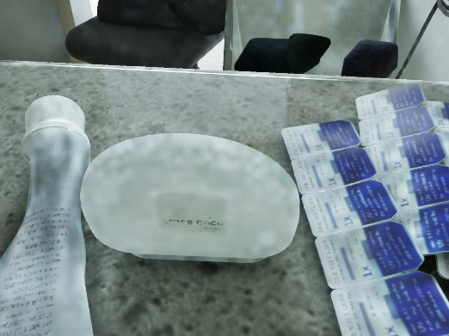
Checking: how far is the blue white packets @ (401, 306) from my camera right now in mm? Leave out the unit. 173
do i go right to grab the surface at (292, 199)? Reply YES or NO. YES
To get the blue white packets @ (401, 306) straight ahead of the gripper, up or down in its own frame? down
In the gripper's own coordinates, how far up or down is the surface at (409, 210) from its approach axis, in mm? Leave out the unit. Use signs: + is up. -16
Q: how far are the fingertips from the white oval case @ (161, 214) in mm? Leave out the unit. 50
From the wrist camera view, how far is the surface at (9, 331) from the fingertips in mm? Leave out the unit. 90
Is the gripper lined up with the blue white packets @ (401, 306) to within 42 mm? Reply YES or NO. NO
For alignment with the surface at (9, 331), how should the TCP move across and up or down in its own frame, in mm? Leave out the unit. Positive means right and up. (-76, -32)
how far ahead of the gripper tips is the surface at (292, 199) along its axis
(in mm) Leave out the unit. 40
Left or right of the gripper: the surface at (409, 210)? right
